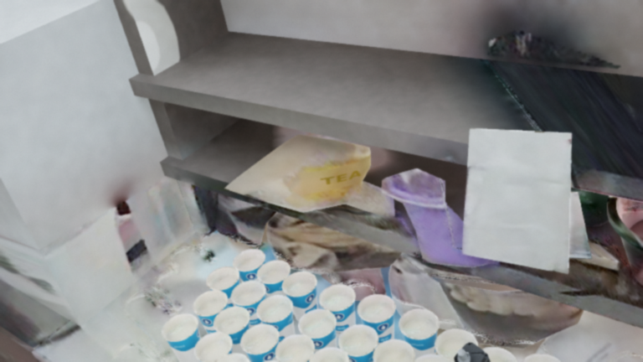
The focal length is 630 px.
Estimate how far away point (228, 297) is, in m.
1.30
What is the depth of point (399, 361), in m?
1.08
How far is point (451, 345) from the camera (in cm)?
109.0
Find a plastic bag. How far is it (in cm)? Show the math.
Position in the image: (326, 174)
Opposite edges: (309, 211), (313, 136)
Span in the image = √((313 - 309)² + (211 - 136)²) = 75 px
Real span ≈ 14.4 cm
Distance = focal length × real span / span in the image = 630 × 14.4 / 75 = 121.0 cm
